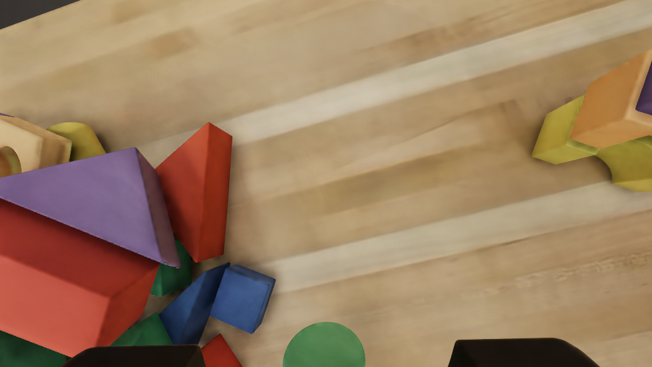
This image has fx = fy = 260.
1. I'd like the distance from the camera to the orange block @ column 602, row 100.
About 14.5 cm
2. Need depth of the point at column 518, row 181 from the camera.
About 20.0 cm
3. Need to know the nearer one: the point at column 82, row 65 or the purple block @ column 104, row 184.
The purple block @ column 104, row 184
